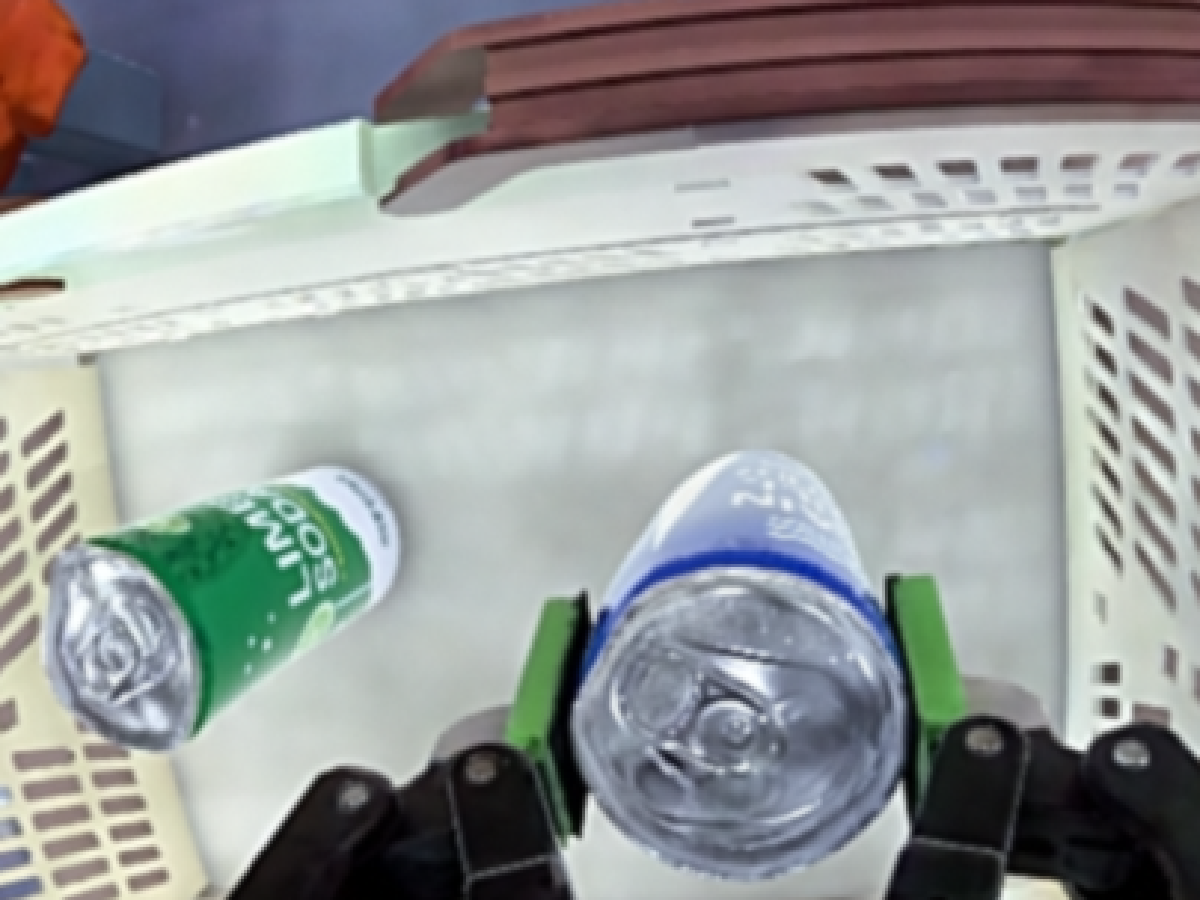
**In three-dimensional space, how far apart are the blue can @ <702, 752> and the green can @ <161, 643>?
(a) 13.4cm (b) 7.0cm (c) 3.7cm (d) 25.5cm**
(a) 13.4cm

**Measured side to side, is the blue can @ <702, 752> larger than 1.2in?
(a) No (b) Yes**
(b) Yes

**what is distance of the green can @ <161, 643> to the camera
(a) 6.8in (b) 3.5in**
(a) 6.8in

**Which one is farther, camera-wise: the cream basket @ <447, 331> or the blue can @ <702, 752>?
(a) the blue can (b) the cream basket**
(b) the cream basket

